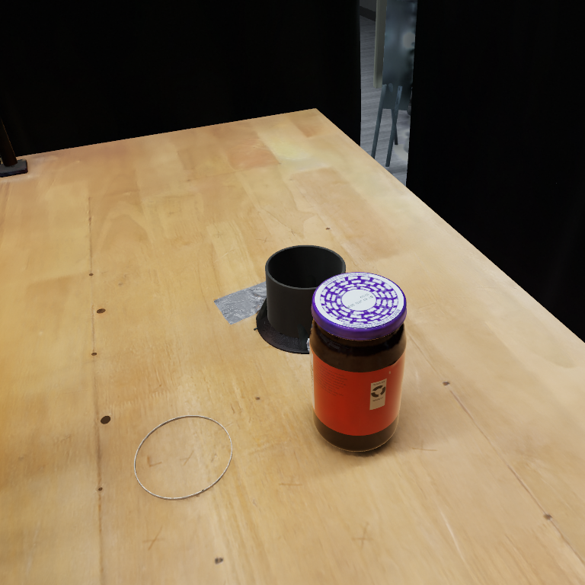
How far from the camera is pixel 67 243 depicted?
70.2 centimetres

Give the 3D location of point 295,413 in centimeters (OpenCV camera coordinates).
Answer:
(0.2, 10.4, 45.7)

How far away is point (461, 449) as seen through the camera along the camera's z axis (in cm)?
41.9

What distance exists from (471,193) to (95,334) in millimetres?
805

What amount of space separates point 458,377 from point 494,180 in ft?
2.06

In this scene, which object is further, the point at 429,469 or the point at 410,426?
the point at 410,426

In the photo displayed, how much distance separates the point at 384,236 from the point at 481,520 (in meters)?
0.38

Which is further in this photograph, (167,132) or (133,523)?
(167,132)

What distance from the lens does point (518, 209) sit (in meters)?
0.94

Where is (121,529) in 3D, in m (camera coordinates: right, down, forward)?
(-0.123, 0.171, 0.381)

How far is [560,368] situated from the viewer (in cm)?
48.2

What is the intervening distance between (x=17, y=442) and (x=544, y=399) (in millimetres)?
451

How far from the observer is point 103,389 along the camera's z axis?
490 millimetres

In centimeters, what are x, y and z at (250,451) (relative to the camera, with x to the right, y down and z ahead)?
(-3.4, 12.9, 42.8)

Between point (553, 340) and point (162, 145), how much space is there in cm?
72.9

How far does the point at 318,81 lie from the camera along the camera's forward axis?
1.12 m

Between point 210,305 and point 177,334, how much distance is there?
5.4 cm

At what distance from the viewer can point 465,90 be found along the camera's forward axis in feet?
3.20

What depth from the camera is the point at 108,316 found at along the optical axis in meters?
0.57

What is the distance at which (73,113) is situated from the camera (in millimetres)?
983

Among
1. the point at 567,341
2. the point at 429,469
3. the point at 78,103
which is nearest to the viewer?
the point at 429,469

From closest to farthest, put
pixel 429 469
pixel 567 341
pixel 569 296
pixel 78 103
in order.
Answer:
pixel 429 469 → pixel 567 341 → pixel 569 296 → pixel 78 103

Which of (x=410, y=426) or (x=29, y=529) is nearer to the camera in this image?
(x=29, y=529)
